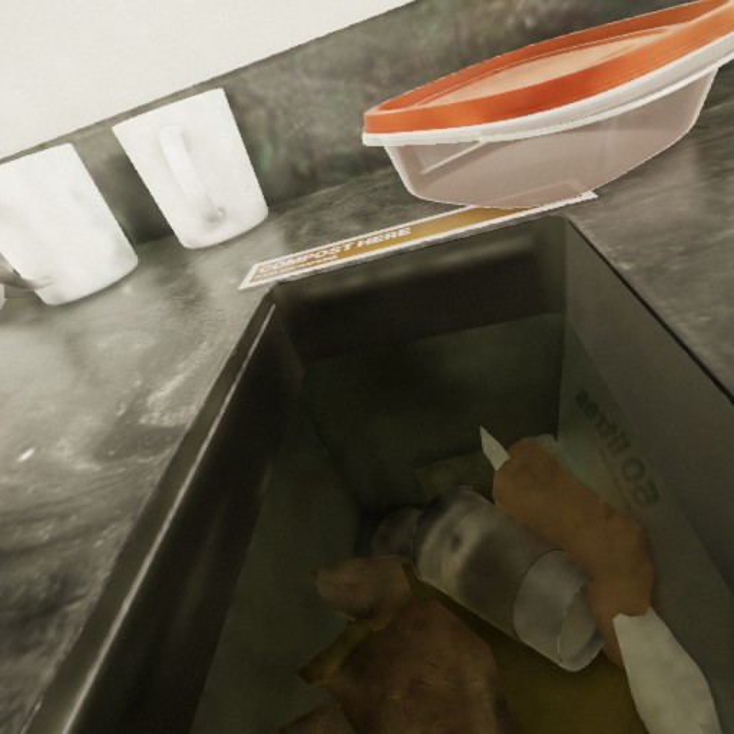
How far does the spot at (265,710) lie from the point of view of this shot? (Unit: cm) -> 27.0
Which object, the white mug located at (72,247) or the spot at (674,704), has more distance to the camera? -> white mug located at (72,247)
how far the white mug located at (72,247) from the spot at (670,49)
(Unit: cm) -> 34.0
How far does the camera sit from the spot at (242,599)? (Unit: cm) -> 27.5
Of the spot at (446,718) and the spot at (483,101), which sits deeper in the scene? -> spot at (446,718)
